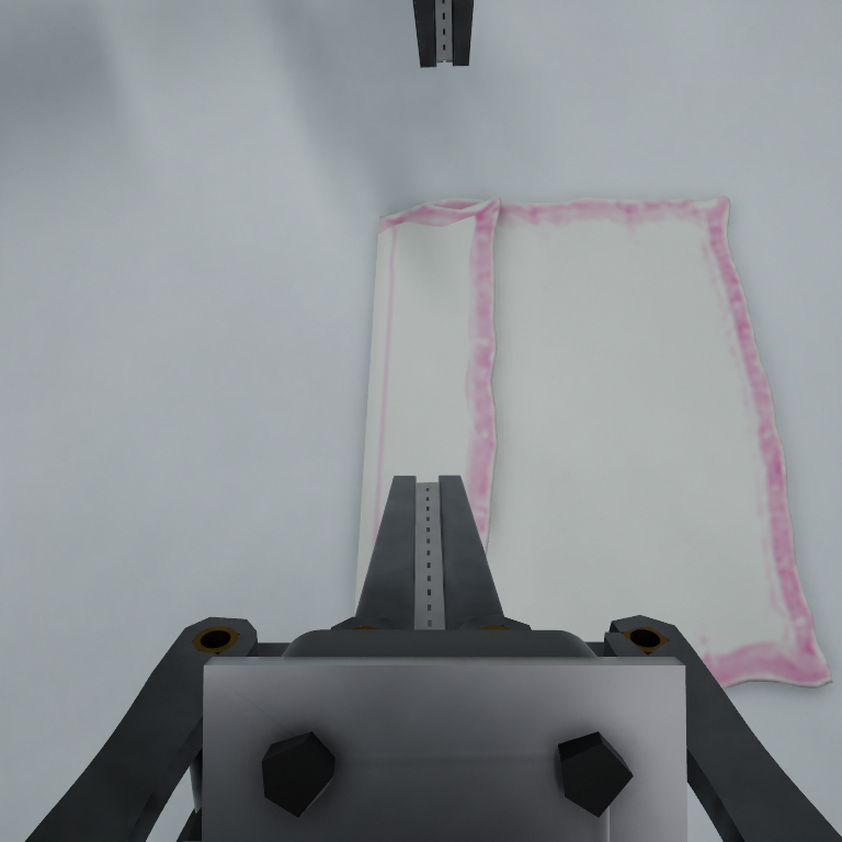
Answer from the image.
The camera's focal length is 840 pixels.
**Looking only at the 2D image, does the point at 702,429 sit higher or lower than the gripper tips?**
higher

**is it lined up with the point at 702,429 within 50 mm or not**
no

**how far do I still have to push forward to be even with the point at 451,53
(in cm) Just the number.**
11.2

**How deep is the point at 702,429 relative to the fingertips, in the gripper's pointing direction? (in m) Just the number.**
0.162

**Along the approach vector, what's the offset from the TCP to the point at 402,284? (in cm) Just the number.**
22.2

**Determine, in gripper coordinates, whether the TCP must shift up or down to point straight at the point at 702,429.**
down

